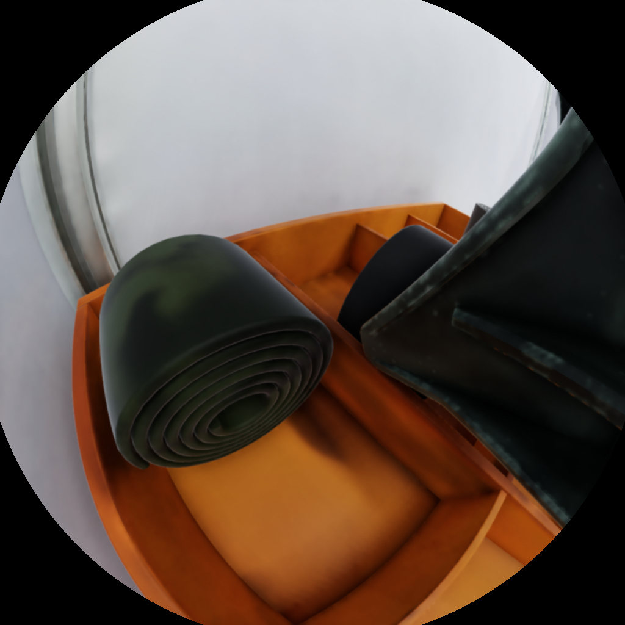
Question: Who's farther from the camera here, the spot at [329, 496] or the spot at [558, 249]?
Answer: the spot at [329, 496]

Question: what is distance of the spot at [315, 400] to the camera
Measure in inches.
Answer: 3.6 inches

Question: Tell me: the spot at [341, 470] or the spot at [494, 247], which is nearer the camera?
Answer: the spot at [494, 247]

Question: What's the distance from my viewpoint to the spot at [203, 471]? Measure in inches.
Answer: 2.5 inches

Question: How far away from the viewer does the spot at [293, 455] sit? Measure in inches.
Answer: 2.9 inches

